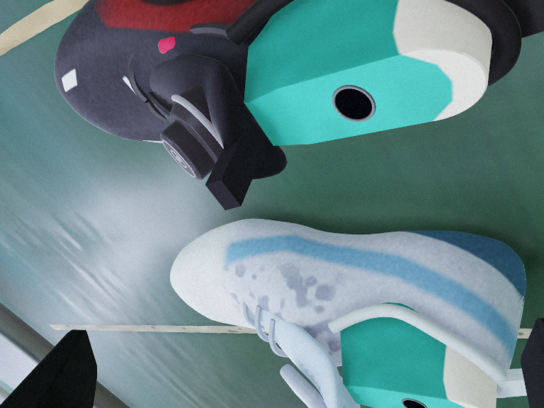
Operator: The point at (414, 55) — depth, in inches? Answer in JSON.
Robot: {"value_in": 6.4}
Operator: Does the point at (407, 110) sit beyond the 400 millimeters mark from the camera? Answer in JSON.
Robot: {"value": false}
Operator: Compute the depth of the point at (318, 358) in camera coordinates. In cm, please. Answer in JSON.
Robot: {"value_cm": 33.4}
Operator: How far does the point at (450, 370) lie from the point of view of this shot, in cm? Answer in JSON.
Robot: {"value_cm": 30.1}
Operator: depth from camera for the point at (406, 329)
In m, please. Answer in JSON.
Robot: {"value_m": 0.324}
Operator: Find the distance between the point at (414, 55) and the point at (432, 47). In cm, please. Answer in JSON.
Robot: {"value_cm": 0.5}
